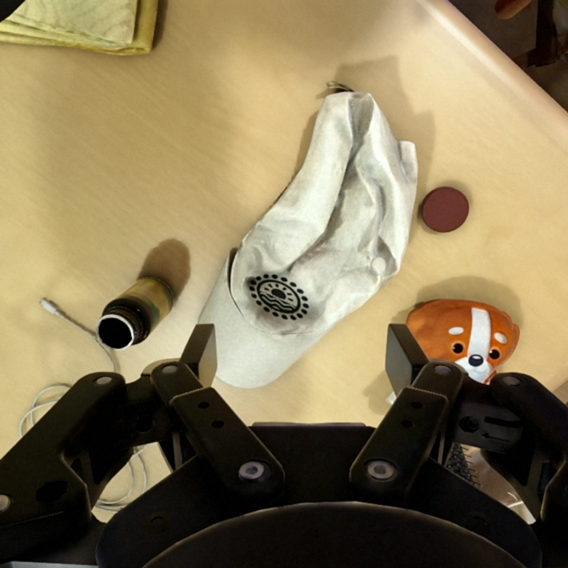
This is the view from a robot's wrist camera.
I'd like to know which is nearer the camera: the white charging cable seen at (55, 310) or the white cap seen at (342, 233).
the white cap
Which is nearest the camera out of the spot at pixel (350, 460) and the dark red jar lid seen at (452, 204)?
the spot at pixel (350, 460)
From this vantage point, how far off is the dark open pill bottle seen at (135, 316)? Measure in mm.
397 mm
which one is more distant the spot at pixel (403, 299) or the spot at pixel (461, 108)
the spot at pixel (403, 299)
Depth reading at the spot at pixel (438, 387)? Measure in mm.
126 mm
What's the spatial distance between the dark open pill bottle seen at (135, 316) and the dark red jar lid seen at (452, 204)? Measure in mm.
301 mm
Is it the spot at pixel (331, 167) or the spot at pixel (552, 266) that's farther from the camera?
the spot at pixel (552, 266)
